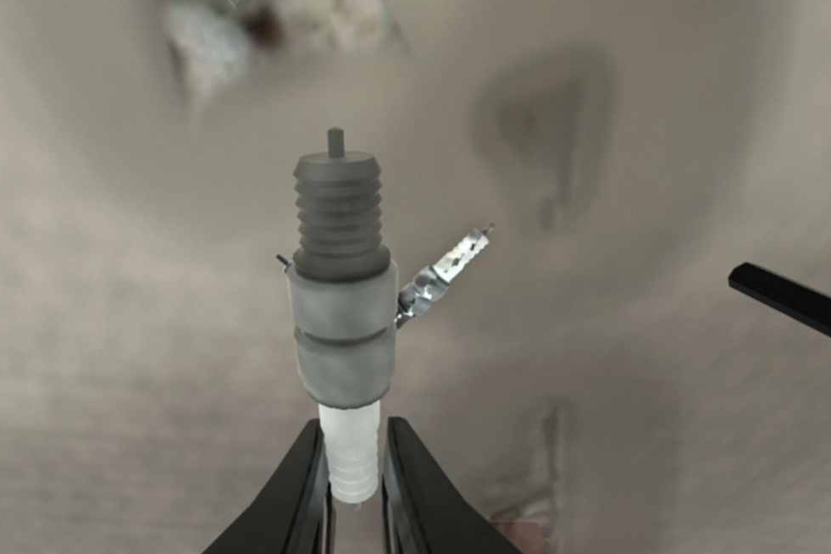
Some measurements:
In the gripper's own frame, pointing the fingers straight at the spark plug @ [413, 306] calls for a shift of 3.6cm to the right and 3.5cm down.
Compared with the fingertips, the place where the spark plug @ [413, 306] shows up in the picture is higher.
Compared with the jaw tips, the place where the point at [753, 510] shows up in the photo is lower.
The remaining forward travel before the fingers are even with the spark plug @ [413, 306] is 13.4cm.
